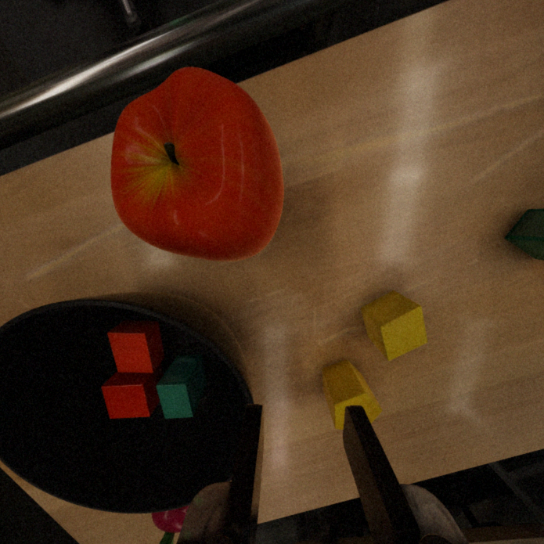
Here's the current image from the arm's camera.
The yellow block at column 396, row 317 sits 139 mm from the camera.
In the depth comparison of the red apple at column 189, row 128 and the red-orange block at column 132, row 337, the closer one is the red apple.
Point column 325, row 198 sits 149 mm from the camera.
